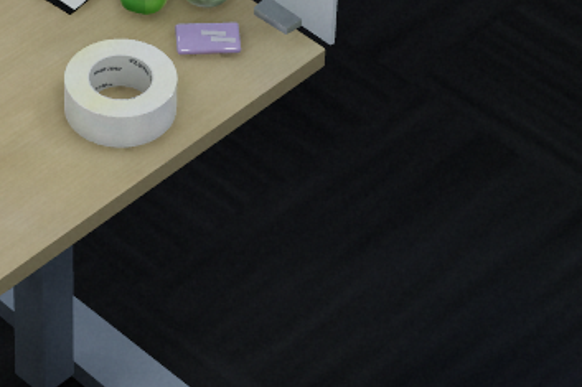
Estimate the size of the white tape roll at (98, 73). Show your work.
Physical size ≈ 13.2 cm
Opposite edges: (64, 93), (176, 93)
Apparent size = 176 - 64 = 112 px
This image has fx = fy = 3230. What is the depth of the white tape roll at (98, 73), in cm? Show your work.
Distance from the camera = focal length × physical size / apparent size = 3230 × 13.2 / 112 = 380.7 cm
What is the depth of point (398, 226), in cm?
479.4
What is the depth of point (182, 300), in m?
4.679
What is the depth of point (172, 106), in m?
3.831
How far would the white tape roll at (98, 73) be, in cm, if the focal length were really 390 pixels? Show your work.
Distance from the camera = focal length × physical size / apparent size = 390 × 13.2 / 112 = 46.0 cm
